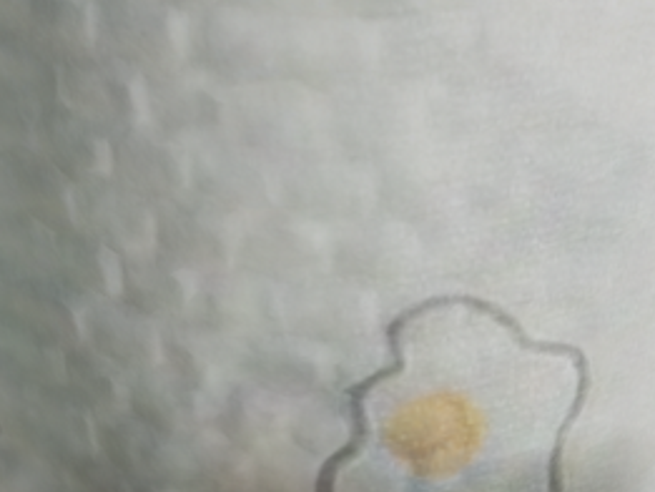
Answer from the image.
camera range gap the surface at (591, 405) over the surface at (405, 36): 0.022 m.
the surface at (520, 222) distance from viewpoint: 0.124 m.
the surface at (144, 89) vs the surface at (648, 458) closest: The surface at (144, 89).
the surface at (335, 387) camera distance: 0.131 m.
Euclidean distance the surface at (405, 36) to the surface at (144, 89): 0.020 m.
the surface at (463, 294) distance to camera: 0.126 m.
